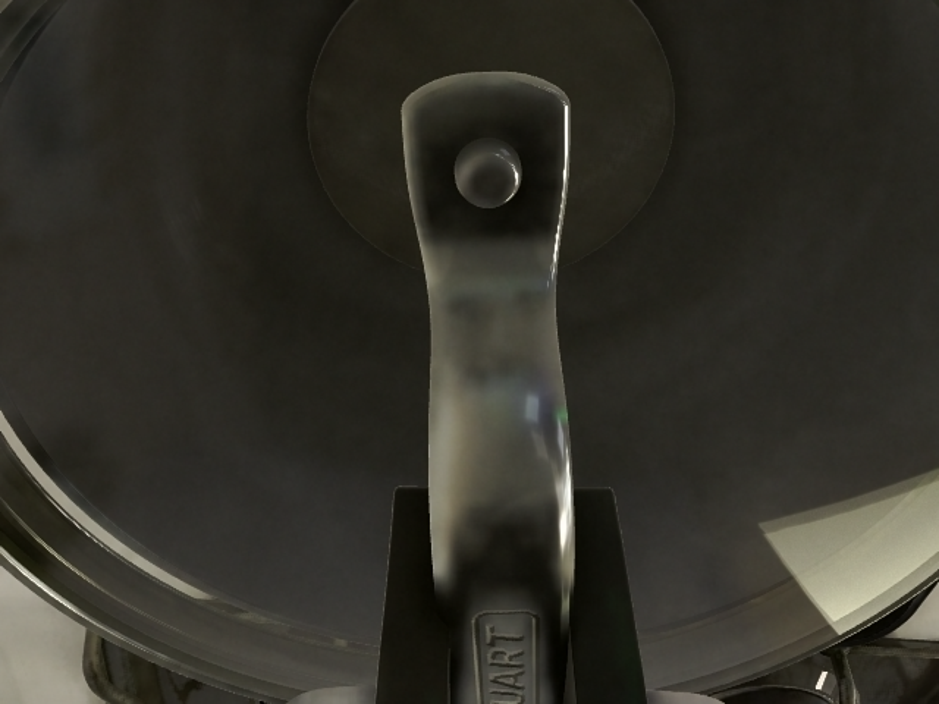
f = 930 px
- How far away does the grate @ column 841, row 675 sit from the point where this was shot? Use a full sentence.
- The distance from the camera to the grate @ column 841, row 675 is 41.1 centimetres.
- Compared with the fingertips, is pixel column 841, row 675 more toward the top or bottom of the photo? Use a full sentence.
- Pixel column 841, row 675 is nearer the bottom of the photo than the fingertips.
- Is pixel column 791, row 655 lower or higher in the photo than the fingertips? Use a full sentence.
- Pixel column 791, row 655 is lower in the photo.
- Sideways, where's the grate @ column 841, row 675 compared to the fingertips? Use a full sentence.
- In the left-right direction, the grate @ column 841, row 675 is displaced from the claw by 16.0 centimetres right.
